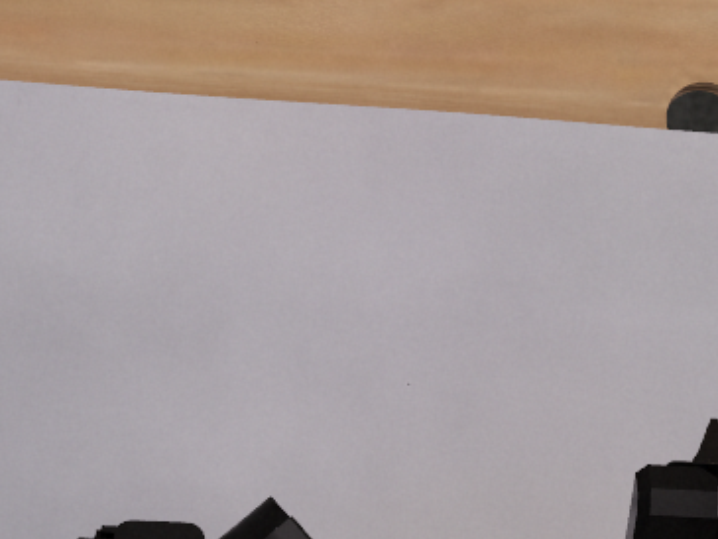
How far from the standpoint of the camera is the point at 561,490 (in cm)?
185.6

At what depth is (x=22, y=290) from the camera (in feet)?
6.144

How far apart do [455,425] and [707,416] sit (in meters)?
0.153

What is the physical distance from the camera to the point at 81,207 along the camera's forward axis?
1888 millimetres

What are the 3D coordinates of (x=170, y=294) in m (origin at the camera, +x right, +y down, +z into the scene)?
(-0.113, 0.015, 1.876)

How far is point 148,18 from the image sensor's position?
6.377ft

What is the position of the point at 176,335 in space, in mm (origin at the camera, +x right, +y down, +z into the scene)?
(-109, 40, 1870)

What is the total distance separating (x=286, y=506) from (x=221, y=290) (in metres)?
0.138

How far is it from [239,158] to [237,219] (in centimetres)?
3.8

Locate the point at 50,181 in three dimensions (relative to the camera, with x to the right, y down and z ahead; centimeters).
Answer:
(-18.6, -5.3, 189.1)

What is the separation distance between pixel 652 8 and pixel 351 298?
274 mm

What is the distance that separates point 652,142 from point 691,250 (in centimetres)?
7.2

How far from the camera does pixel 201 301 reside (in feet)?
6.155

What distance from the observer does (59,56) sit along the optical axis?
6.347ft

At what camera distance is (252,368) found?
1.867m

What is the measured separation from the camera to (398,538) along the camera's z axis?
184.4 centimetres

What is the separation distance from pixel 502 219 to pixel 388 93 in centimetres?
11.2

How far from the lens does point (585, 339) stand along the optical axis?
1.881 m
